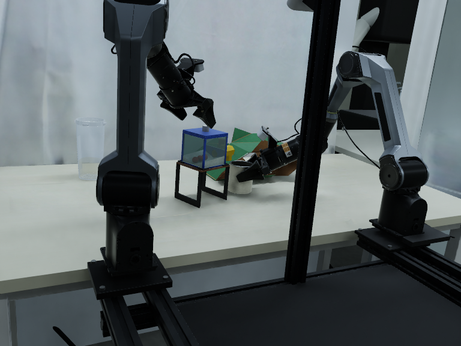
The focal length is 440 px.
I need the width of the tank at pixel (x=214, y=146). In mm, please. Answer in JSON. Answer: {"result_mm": 81}
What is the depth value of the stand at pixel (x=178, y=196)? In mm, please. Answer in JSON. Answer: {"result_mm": 1167}
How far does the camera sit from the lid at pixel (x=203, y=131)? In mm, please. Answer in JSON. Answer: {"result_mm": 1127}
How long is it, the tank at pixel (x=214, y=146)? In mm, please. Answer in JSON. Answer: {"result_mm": 118}
